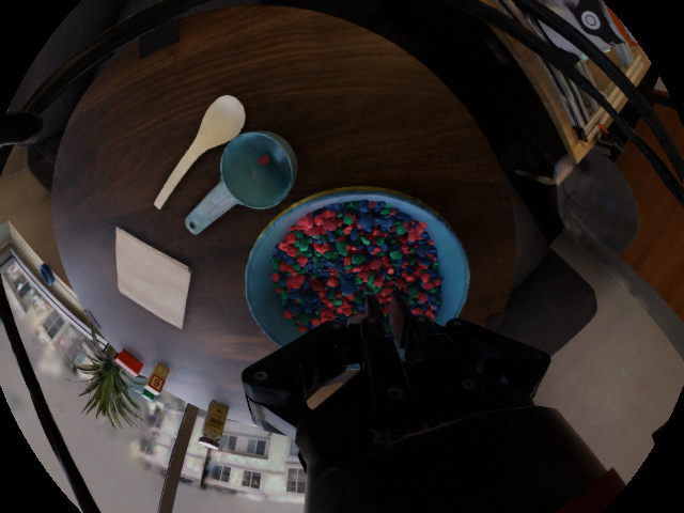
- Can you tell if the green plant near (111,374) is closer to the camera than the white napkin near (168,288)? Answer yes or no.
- no
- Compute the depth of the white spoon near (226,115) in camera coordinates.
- roughly 17.3 cm
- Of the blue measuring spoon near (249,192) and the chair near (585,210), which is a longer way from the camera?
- the chair
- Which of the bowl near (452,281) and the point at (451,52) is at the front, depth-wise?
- the bowl near (452,281)
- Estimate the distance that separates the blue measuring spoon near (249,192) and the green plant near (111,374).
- roughly 92.6 cm
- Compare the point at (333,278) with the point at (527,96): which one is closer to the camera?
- the point at (333,278)
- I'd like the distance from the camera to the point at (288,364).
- roughly 8.6 cm
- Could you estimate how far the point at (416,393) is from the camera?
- roughly 7.3 cm
